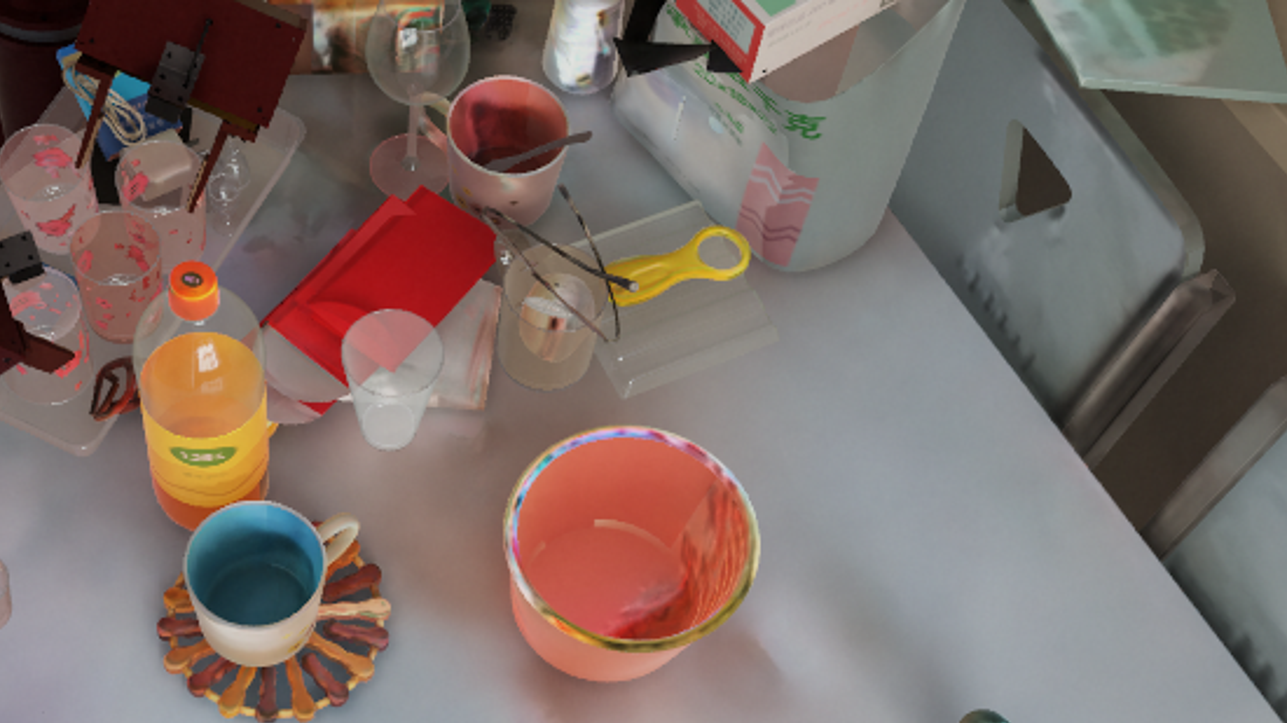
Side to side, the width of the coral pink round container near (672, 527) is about 0.6 feet.
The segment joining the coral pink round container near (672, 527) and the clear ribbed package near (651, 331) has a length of 0.6 feet.
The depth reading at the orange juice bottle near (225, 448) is 4.6 feet.
